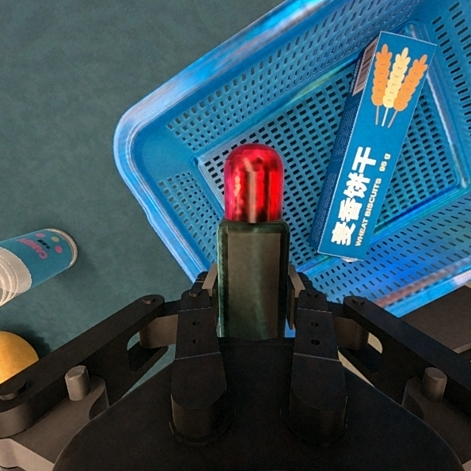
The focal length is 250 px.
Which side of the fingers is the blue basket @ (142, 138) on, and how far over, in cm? Around 8.3 cm left.
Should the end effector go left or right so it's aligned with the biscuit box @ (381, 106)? I'm going with right.
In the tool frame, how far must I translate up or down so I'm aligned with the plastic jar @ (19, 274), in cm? In gripper coordinates, the vertical correction needed to align with the plastic jar @ (19, 274) is 2.7 cm down.
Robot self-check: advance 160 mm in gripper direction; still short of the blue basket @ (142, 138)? No
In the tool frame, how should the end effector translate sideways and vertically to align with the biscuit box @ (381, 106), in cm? It's 12.1 cm right and 12.3 cm up in the gripper's frame.
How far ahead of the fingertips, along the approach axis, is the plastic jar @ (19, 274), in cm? 7.4 cm ahead.
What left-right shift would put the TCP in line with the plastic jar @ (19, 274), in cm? Approximately 21.4 cm left.
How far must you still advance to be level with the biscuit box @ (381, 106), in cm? Around 11.6 cm forward.
